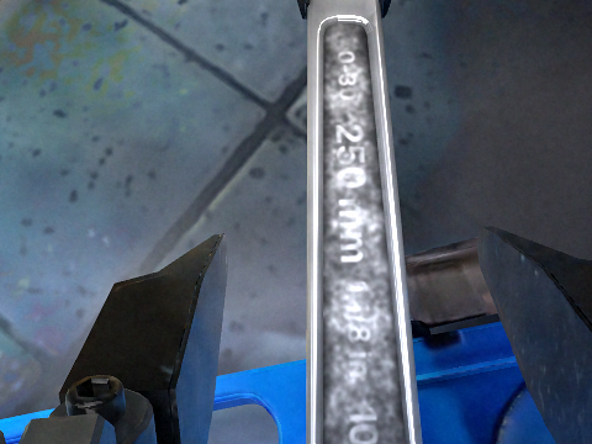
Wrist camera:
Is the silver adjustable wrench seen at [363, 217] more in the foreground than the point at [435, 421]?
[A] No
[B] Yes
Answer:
B
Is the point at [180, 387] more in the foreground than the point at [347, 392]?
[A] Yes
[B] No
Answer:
A
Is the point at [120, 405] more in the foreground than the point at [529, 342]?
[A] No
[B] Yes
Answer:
B
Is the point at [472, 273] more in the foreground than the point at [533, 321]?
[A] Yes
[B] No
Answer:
B
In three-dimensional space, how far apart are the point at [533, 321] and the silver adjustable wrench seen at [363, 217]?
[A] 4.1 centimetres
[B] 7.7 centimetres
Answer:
B
